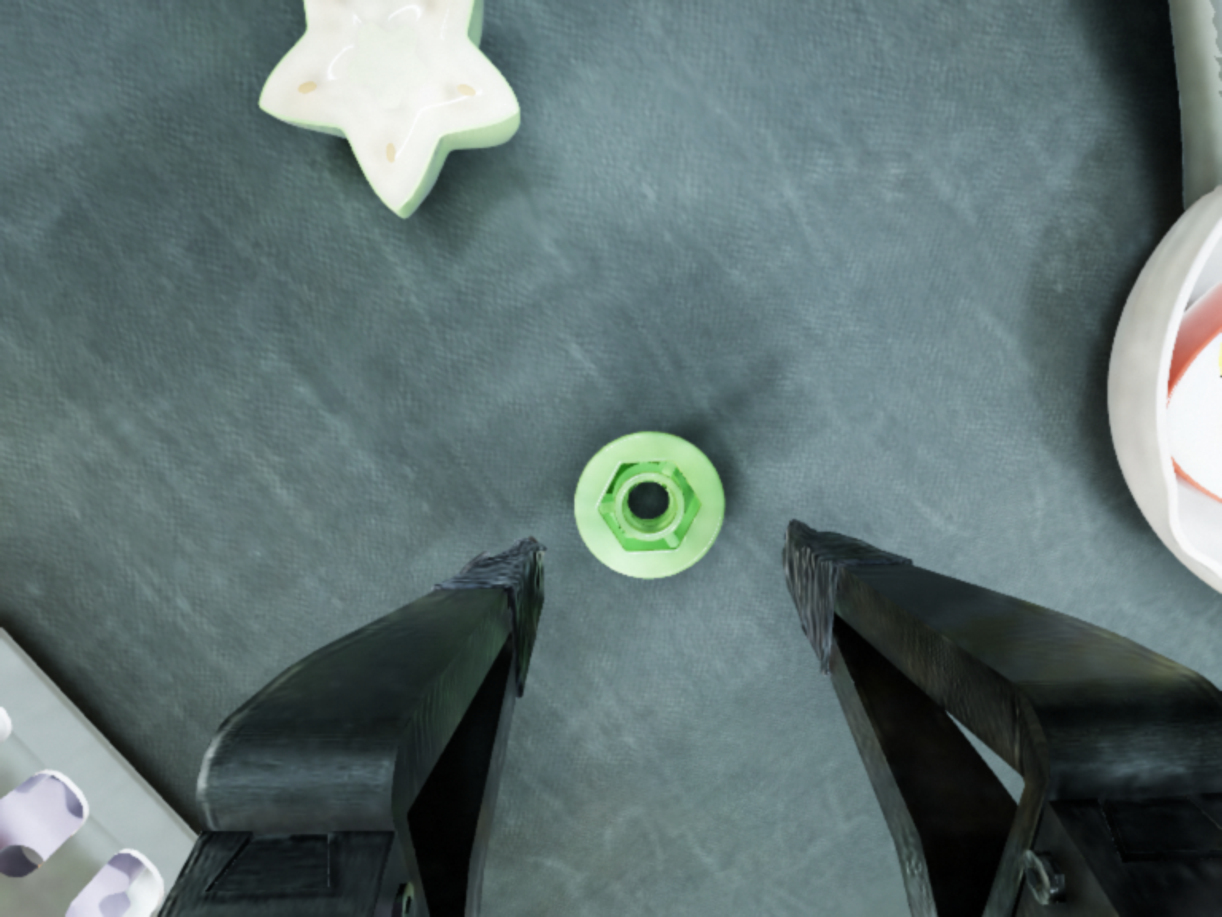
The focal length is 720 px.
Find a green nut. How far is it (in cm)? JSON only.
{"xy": [638, 543], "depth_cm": 17.2}
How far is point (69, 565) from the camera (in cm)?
18.2
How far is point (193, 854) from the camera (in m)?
0.070
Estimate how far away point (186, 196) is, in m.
0.167
